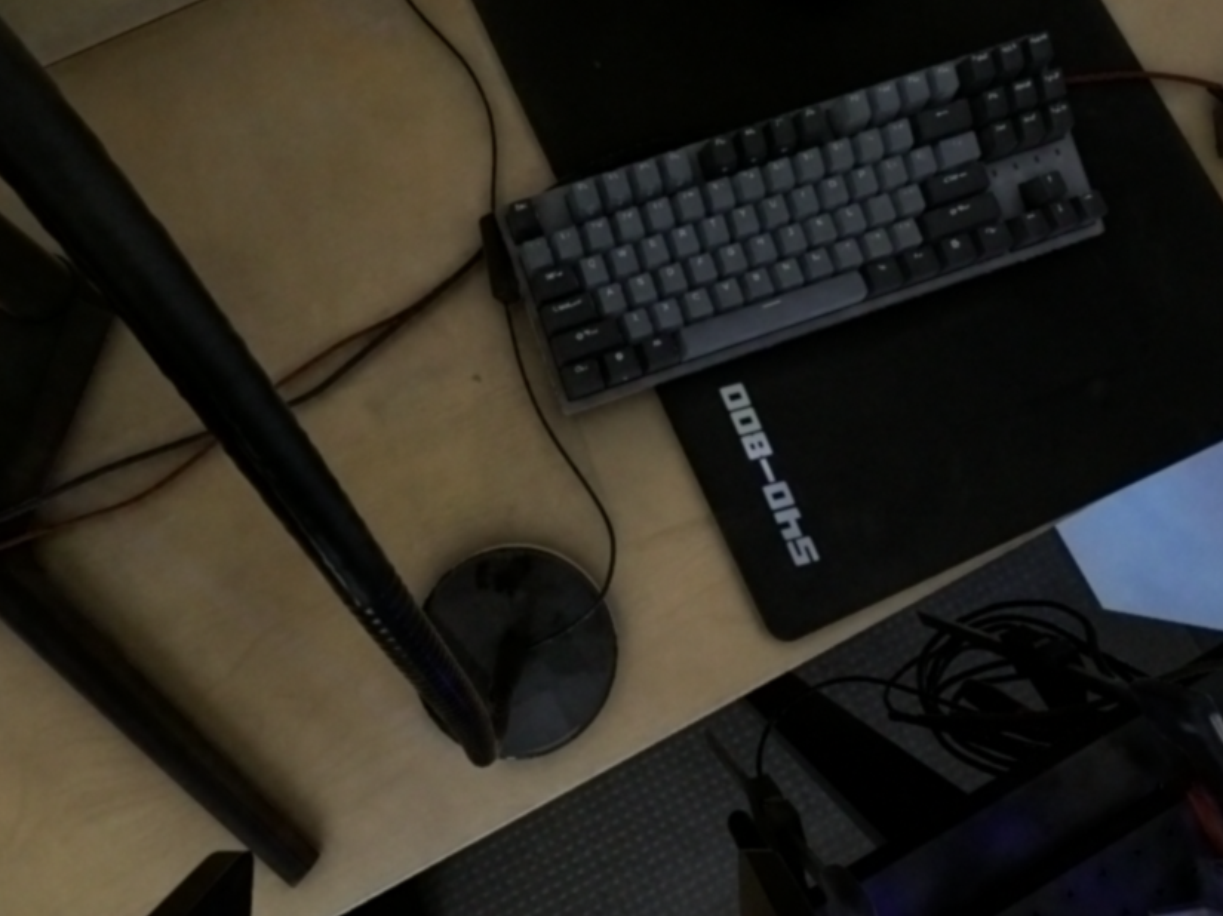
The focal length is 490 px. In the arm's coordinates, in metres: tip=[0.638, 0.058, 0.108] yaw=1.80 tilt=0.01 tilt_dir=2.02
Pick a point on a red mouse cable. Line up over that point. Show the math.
Red mouse cable: pixel (79, 519)
Spot straight below the gripper: (539, 632)
Offset right in the picture ~ -0.277 m
Offset up in the picture ~ 0.065 m
Picture right, in the arm's axes = (cos(yaw), sin(yaw)) = (cos(1.80), sin(1.80)) = (-0.227, 0.974)
Picture up, in the arm's axes = (-sin(yaw), cos(yaw)) = (-0.974, -0.227)
Move = offset right * picture right + offset up * picture up = -0.277 * (-0.227, 0.974) + 0.065 * (-0.974, -0.227) = (0.000, -0.285) m
Goal = tip + move = (0.638, 0.058) + (0.000, -0.285) = (0.638, -0.227) m
Distance to move = sqrt(0.000**2 + (-0.285)**2) = 0.285 m
Already lined up (within 0.02 m)? 0.285 >= 0.02, so no
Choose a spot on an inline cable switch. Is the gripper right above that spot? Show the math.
Inline cable switch: pixel (495, 260)
Spot straight below the gripper: (539, 632)
Offset right in the picture ~ -0.027 m
Offset up in the picture ~ 0.221 m
Picture right, in the arm's axes = (cos(yaw), sin(yaw)) = (cos(1.80), sin(1.80)) = (-0.227, 0.974)
Picture up, in the arm's axes = (-sin(yaw), cos(yaw)) = (-0.974, -0.227)
Move = offset right * picture right + offset up * picture up = -0.027 * (-0.227, 0.974) + 0.221 * (-0.974, -0.227) = (-0.209, -0.076) m
Goal = tip + move = (0.638, 0.058) + (-0.209, -0.076) = (0.429, -0.018) m
Distance to move = sqrt((-0.209)**2 + (-0.076)**2) = 0.222 m
Lined up (within 0.02 m)? 0.222 >= 0.02, so no
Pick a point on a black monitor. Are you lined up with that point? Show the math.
Black monitor: pixel (14, 383)
Spot straight below the gripper: (539, 632)
Offset right in the picture ~ -0.308 m
Offset up in the picture ~ 0.144 m
Picture right, in the arm's axes = (cos(yaw), sin(yaw)) = (cos(1.80), sin(1.80)) = (-0.227, 0.974)
Picture up, in the arm's axes = (-sin(yaw), cos(yaw)) = (-0.974, -0.227)
Move = offset right * picture right + offset up * picture up = -0.308 * (-0.227, 0.974) + 0.144 * (-0.974, -0.227) = (-0.070, -0.333) m
Goal = tip + move = (0.638, 0.058) + (-0.070, -0.333) = (0.568, -0.275) m
Distance to move = sqrt((-0.070)**2 + (-0.333)**2) = 0.340 m
Lined up (within 0.02 m)? 0.340 >= 0.02, so no
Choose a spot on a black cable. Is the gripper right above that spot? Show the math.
Black cable: pixel (132, 460)
Spot straight below the gripper: (539, 632)
Offset right in the picture ~ -0.244 m
Offset up in the picture ~ 0.100 m
Picture right, in the arm's axes = (cos(yaw), sin(yaw)) = (cos(1.80), sin(1.80)) = (-0.227, 0.974)
Picture up, in the arm's axes = (-sin(yaw), cos(yaw)) = (-0.974, -0.227)
Move = offset right * picture right + offset up * picture up = -0.244 * (-0.227, 0.974) + 0.100 * (-0.974, -0.227) = (-0.042, -0.260) m
Goal = tip + move = (0.638, 0.058) + (-0.042, -0.260) = (0.596, -0.202) m
Distance to move = sqrt((-0.042)**2 + (-0.260)**2) = 0.263 m
Lined up (within 0.02 m)? 0.263 >= 0.02, so no
